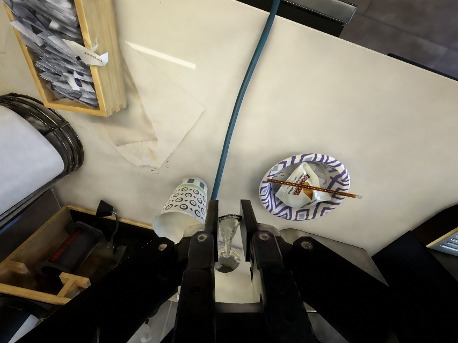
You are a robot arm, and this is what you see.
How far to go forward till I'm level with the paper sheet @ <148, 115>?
About 0.205 m
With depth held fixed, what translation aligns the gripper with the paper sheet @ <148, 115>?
Left: 0.128 m / up: 0.058 m
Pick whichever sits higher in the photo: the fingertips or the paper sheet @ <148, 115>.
The paper sheet @ <148, 115>
